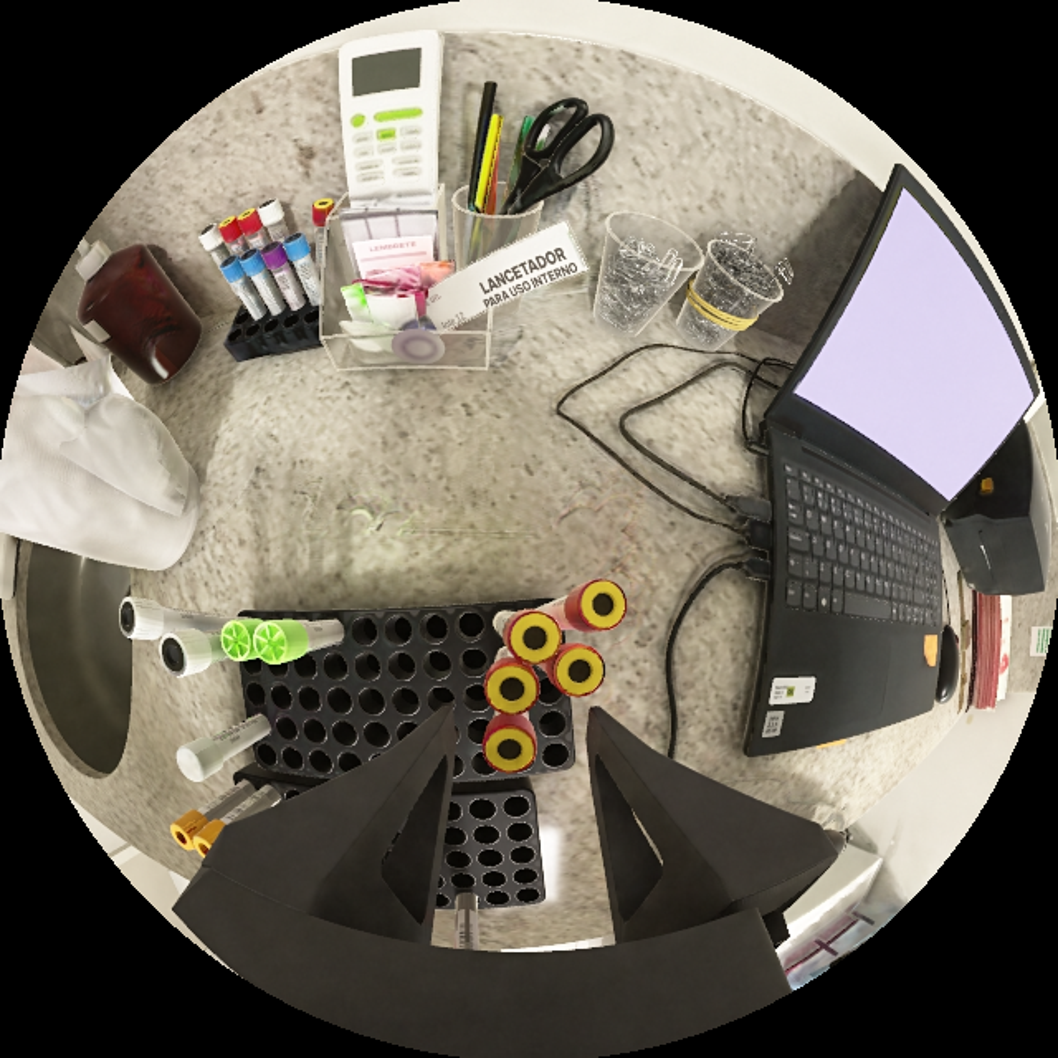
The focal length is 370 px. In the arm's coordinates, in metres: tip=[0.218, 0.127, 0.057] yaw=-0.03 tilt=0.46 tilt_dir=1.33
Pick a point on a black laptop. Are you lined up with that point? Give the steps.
Black laptop: at (885, 432)
Going straight down, the gripper lands at: (510, 693)
Gap right in the picture ≈ 0.333 m
Gap up in the picture ≈ 0.167 m
Picture right, in the arm's axes = (cos(yaw), sin(yaw)) = (cos(-0.03), sin(-0.03)) = (1.000, -0.030)
Picture up, in the arm's axes = (-sin(yaw), cos(yaw)) = (0.030, 1.000)
Move = gap right × picture right + gap up × picture up = 0.333 × (1.000, -0.030) + 0.167 × (0.030, 1.000) = (0.338, 0.157) m
Goal = tip + move = (0.218, 0.127) + (0.338, 0.157) = (0.556, 0.284) m
Length of the move = √(0.338² + 0.157²) = 0.373 m
Lined up (within 0.02 m)? 0.373 ≥ 0.02, so no
